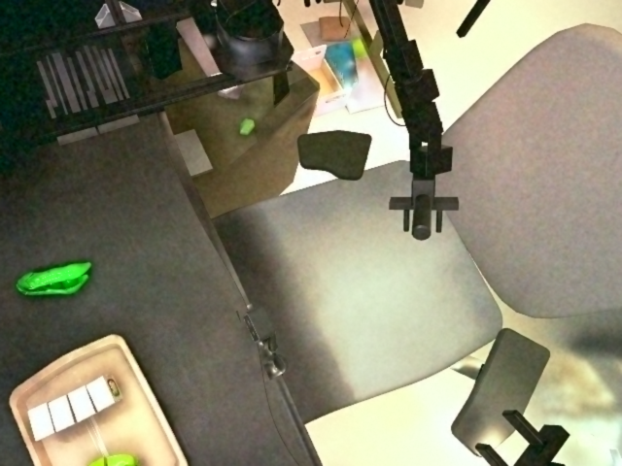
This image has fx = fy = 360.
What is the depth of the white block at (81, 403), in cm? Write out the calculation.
Real size ≈ 3.7 cm
Endpoints: (75, 390), (88, 417)
Apparent size = √((88 - 75)² + (417 - 390)²) = 30 px
Depth = focal length · real size / apparent size = 360 · 3.7 / 30 = 44.4 cm
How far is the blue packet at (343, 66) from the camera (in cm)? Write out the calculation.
Real size ≈ 11.3 cm
Endpoints: (331, 69), (356, 64)
Apparent size = √((356 - 331)² + (69 - 64)²) = 25 px
Depth = focal length · real size / apparent size = 360 · 11.3 / 25 = 162.7 cm
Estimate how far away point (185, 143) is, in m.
0.817
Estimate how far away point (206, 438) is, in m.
0.495
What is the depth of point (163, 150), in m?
0.611
